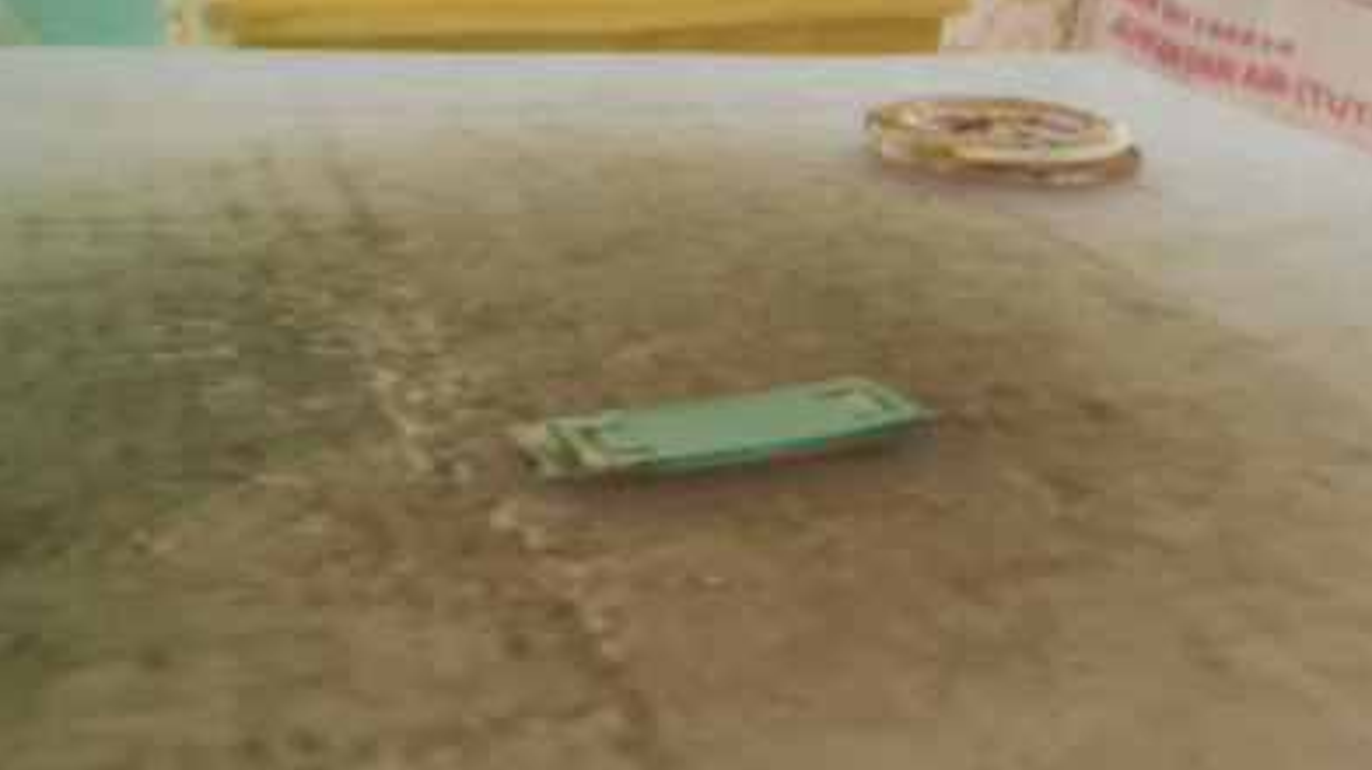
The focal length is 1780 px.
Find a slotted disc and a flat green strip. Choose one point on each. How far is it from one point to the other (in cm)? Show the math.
Slotted disc: pixel (1072, 124), depth ~ 25.7 cm
Flat green strip: pixel (848, 414), depth ~ 14.4 cm
Difference in the image plane ~ 5.7 cm
Depth difference = 25.7 - 14.4 = 11.3 cm
Straight-line distance = sqrt(difference in the image plane**2 + depth difference**2) = sqrt(5.7**2 + 11.3**2) = 12.7 cm
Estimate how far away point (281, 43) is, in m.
0.425
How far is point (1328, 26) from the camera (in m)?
0.495
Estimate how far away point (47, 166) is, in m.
0.217
